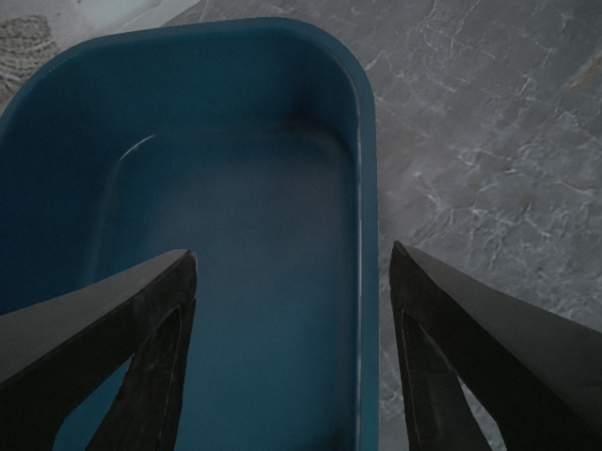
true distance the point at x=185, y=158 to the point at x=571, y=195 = 19.0 cm
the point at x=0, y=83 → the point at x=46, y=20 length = 5.6 cm
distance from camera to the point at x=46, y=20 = 31.7 cm
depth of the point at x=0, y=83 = 33.4 cm
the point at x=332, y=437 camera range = 20.7 cm
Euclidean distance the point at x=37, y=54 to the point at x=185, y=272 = 30.3 cm
